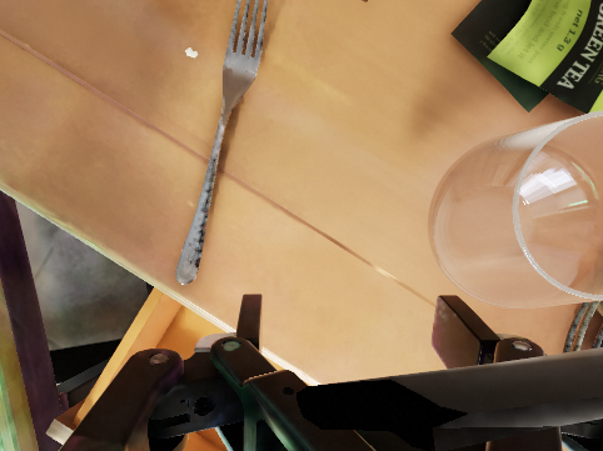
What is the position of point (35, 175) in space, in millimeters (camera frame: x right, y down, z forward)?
(-171, -29, 279)

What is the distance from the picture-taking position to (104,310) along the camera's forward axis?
1138mm

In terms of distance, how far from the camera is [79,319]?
3.721 feet

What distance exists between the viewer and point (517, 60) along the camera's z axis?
28.2cm

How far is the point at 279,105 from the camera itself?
0.286 metres

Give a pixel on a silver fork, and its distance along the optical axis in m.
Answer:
[235,76], 0.286 m

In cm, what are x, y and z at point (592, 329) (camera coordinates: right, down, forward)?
(18.0, 6.9, 27.8)

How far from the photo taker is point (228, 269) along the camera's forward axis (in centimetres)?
27.6

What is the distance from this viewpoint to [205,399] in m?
0.110

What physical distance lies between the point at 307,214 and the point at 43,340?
357 millimetres

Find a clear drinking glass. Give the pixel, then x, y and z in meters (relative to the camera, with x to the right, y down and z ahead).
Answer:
(573,184), at (0.148, -0.019, 0.258)

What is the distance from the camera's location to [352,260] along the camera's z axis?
10.97 inches

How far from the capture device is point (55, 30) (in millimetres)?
288

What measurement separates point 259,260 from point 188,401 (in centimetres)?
17.2
